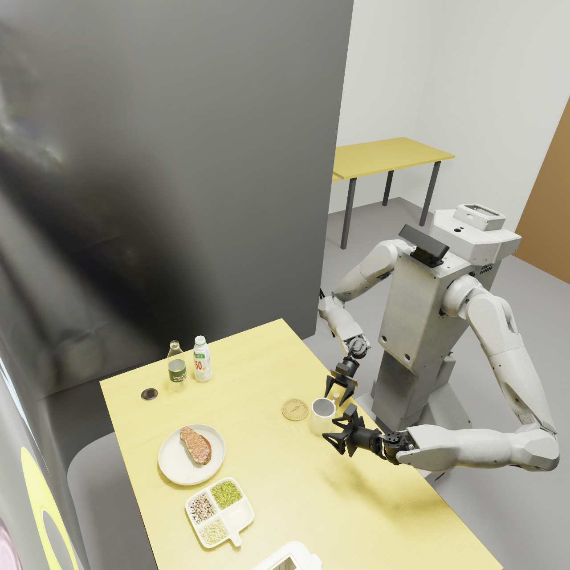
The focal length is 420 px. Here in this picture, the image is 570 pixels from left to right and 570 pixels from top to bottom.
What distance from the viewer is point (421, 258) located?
54.70 inches

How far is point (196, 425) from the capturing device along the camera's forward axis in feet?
4.666

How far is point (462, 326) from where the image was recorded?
64.89 inches

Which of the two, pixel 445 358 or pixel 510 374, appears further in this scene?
pixel 445 358

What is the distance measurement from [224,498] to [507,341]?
981 millimetres

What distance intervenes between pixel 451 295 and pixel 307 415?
65.7 cm

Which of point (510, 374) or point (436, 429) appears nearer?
point (436, 429)

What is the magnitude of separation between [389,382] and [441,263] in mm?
645

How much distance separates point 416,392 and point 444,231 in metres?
0.679

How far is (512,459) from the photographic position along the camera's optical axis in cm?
115.7

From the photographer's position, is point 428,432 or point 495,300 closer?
point 428,432

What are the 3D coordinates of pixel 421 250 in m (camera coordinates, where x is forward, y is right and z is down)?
(1.380, 0.448, -0.115)

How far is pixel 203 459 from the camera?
131.8cm

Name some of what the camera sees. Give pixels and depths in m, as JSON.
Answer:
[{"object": "mug", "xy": [327, 408], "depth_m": 1.469}, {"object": "clear water bottle", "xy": [180, 360], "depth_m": 1.481}, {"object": "white juice bottle", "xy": [202, 365], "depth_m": 1.569}, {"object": "white sectioned dish", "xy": [234, 515], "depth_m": 1.210}, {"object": "reddish-brown steak", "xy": [201, 454], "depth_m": 1.330}]

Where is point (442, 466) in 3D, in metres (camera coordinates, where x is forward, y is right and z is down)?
(1.125, 0.423, 0.487)

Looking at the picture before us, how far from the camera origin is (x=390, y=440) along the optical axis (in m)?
1.117

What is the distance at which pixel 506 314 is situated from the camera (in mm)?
1336

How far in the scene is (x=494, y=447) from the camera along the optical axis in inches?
44.88
